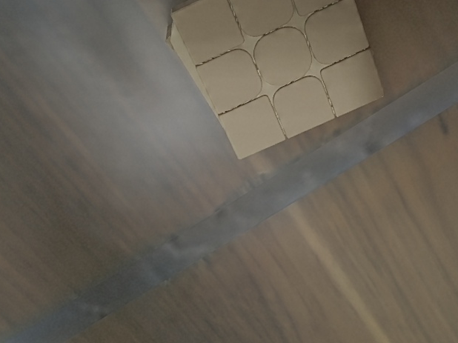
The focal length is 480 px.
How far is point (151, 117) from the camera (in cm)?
21.4
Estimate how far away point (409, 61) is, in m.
0.216
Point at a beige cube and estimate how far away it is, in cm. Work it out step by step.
Position in the image: (310, 59)
Opposite edges: (191, 75), (355, 3)
Apparent span = sqrt((355 - 191)^2 + (75 - 3)^2) = 179 px
Physical span: about 5.8 cm
Distance from the camera = focal length * physical span / apparent span = 480 * 5.8 / 179 = 15.6 cm
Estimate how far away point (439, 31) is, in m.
0.212
